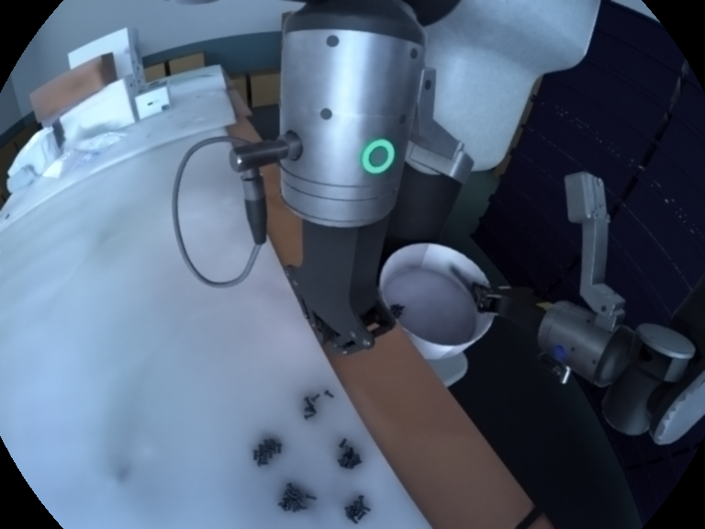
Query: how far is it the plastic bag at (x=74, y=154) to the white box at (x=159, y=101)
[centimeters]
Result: 36.6 cm.
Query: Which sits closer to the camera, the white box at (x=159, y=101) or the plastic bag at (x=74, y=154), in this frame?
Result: The plastic bag.
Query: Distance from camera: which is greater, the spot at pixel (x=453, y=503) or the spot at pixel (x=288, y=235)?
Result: The spot at pixel (x=288, y=235).
